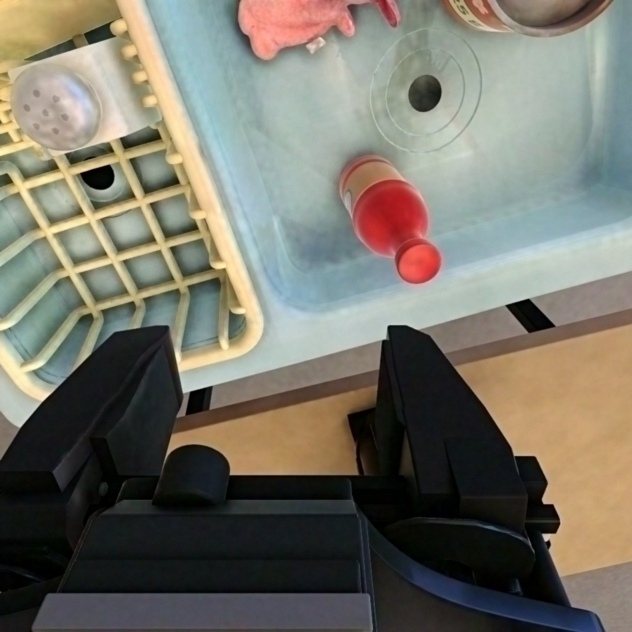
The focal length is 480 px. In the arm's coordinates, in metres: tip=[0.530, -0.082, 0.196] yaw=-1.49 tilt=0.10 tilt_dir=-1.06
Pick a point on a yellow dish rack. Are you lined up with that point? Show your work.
Yellow dish rack: at (36, 16)
Where the gripper would land: (270, 186)
Offset right in the image ≈ -0.084 m
Offset up in the image ≈ 0.079 m
Image right, in the arm's axes = (cos(yaw), sin(yaw)) = (cos(-1.49), sin(-1.49)) = (0.081, -0.997)
Image up, in the arm's axes = (-sin(yaw), cos(yaw)) = (0.997, 0.081)
Move = offset right × image right + offset up × image up = -0.084 × (0.081, -0.997) + 0.079 × (0.997, 0.081) = (0.072, 0.090) m
Goal = tip + move = (0.530, -0.082) + (0.072, 0.090) = (0.602, 0.008) m
Length of the move = √(0.072² + 0.090²) = 0.115 m
Lined up (within 0.02 m)? 0.115 ≥ 0.02, so no
